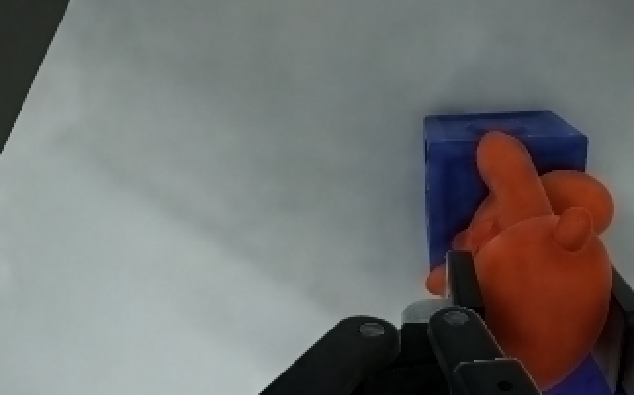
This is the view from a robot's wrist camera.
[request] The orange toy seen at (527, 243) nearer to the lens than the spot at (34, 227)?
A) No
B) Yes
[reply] B
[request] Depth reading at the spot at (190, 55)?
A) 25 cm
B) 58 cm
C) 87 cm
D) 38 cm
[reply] A
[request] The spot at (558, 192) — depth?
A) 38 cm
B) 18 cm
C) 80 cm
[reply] B
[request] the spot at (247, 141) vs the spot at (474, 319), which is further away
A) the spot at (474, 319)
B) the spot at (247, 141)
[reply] B
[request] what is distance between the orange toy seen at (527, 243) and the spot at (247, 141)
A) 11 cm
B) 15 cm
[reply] B
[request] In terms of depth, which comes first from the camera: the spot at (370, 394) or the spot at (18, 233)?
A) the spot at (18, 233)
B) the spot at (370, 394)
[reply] B
